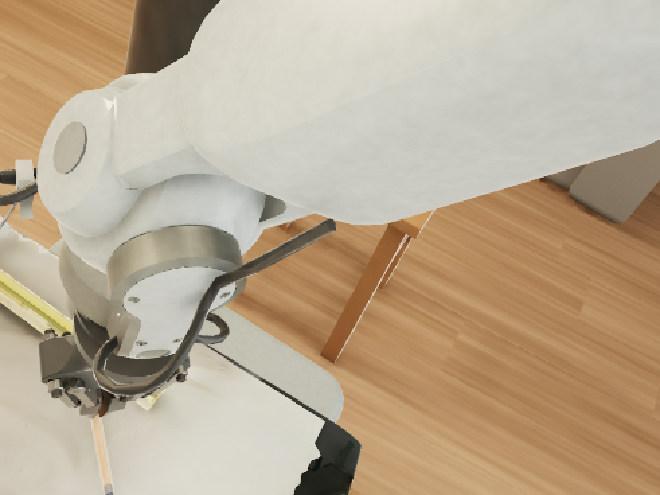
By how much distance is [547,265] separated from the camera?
213.9cm

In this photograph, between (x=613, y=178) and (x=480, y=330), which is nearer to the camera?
(x=480, y=330)

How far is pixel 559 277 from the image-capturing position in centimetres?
212.0

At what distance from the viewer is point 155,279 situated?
0.307 meters

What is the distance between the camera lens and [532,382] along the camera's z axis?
1.823m

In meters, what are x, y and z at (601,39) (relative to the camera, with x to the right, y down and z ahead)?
(0.067, -0.051, 0.197)

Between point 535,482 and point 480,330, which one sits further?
point 480,330

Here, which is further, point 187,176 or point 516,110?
point 187,176

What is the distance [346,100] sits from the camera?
0.227 meters

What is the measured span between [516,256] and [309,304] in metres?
0.660

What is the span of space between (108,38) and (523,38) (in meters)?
2.202

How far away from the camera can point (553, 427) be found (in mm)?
1750

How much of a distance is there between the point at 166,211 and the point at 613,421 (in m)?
1.721

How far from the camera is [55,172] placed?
1.044 feet

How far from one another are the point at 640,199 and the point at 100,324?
211.7 cm

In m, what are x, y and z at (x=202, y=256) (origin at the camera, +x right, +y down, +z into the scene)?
(-0.050, 0.003, 0.306)

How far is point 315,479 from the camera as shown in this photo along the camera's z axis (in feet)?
2.123
